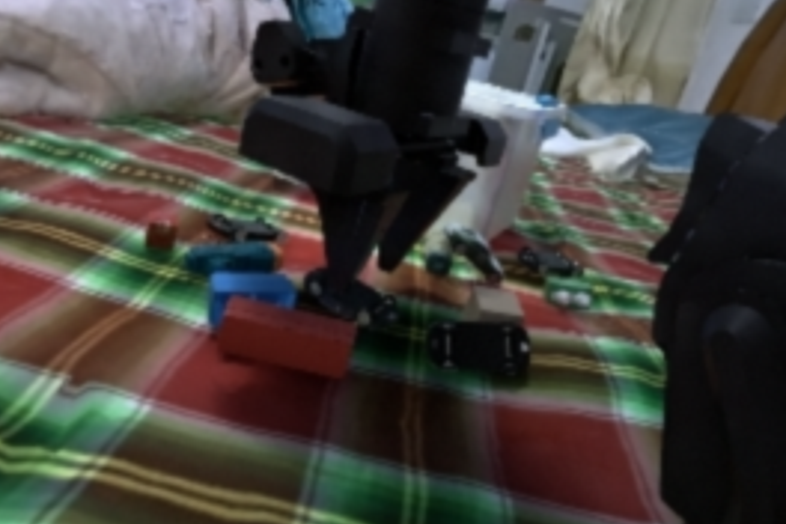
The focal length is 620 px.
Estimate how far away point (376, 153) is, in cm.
26.0
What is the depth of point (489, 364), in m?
0.34
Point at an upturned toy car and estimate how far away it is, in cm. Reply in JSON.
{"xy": [489, 355], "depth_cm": 33.8}
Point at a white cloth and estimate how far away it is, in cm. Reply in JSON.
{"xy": [623, 150], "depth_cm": 109.4}
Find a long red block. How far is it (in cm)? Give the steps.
Location: (272, 328)
Endpoints: (220, 321), (351, 351)
Size in pixels = √((351 − 220)² + (351 − 321)²) = 134 px
Actual size ≈ 6.6 cm
Distance from the camera = focal length × actual size / size in pixels = 620 × 6.6 / 134 = 30.5 cm
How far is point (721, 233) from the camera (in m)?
0.14
